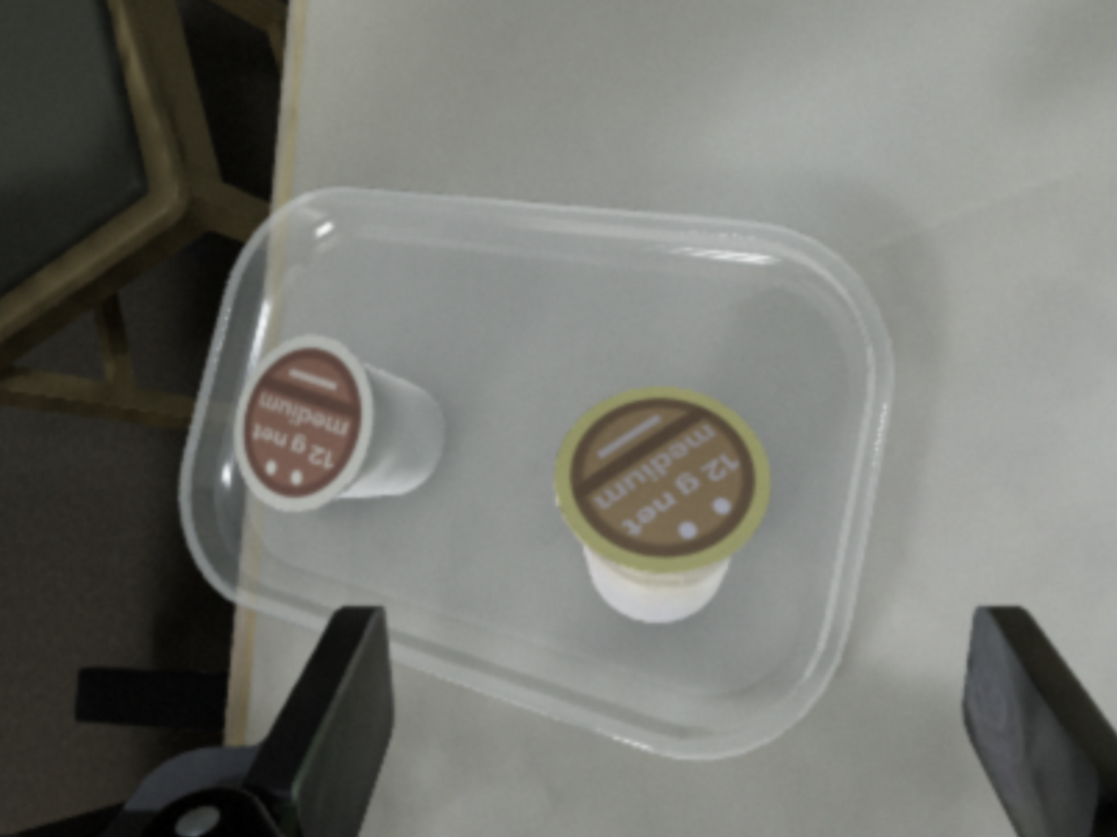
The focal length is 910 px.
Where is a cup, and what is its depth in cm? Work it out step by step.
Pixel: (662, 501)
Edges: (594, 580), (717, 400)
Size in pixels = √((717 - 594)² + (580 - 400)²) = 218 px
Real size ≈ 5.4 cm
Depth = focal length · real size / size in pixels = 910 · 5.4 / 218 = 22.5 cm
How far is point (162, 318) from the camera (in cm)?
144.2
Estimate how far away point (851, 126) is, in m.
0.258
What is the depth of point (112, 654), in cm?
136.8
